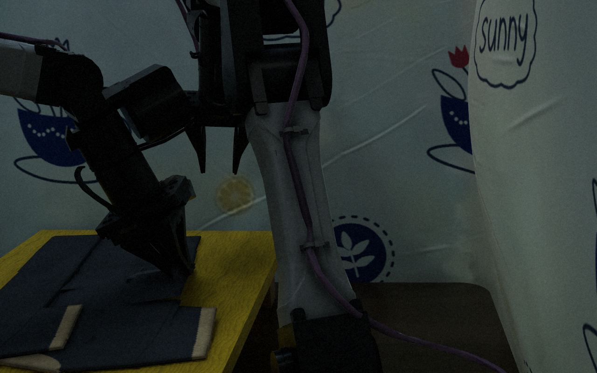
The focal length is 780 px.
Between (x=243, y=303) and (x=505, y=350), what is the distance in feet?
1.115

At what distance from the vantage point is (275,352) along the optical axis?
0.650 m

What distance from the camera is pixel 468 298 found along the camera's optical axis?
1.136 metres

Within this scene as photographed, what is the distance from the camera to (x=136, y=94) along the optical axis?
2.736 feet

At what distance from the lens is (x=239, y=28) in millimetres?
689

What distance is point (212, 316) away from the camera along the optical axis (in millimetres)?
836

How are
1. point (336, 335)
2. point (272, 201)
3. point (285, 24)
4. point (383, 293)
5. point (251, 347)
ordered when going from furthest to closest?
point (383, 293), point (251, 347), point (285, 24), point (272, 201), point (336, 335)

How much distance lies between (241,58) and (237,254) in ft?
1.404

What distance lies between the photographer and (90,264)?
1033 millimetres

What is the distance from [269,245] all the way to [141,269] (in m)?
0.190

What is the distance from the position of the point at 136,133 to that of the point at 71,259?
10.58 inches

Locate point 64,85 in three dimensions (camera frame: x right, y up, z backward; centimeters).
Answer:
(-23.5, 10.1, -77.8)

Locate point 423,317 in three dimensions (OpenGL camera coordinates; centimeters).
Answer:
(17.4, -18.2, -107.9)

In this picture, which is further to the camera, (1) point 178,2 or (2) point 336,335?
(1) point 178,2

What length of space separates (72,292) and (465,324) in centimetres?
51.6

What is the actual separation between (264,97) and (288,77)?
0.033 m

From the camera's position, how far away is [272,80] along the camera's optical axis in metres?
0.696

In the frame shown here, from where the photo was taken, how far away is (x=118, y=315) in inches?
33.25

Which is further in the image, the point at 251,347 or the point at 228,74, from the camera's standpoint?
the point at 251,347

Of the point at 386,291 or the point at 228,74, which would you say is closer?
the point at 228,74

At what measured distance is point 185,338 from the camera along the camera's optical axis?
2.619 ft

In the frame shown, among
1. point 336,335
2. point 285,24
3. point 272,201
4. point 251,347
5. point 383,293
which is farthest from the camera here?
point 383,293

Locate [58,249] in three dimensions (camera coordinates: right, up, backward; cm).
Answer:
(-33.5, -8.8, -108.3)
